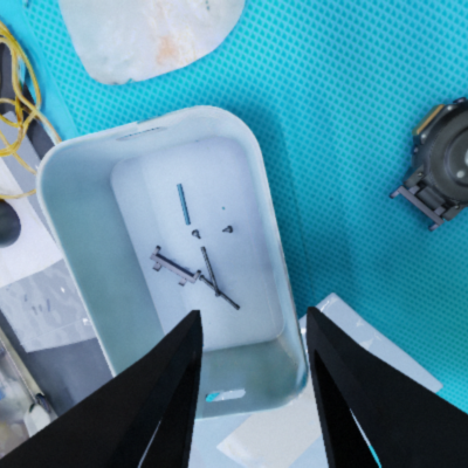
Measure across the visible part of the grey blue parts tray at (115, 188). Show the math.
Physical size ≈ 8.8 cm
Opposite edges: (79, 297), (281, 246)
Apparent size = √((281 - 79)² + (297 - 246)²) = 208 px
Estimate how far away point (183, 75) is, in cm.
14.2
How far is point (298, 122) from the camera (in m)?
0.145
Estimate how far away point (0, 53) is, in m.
0.146
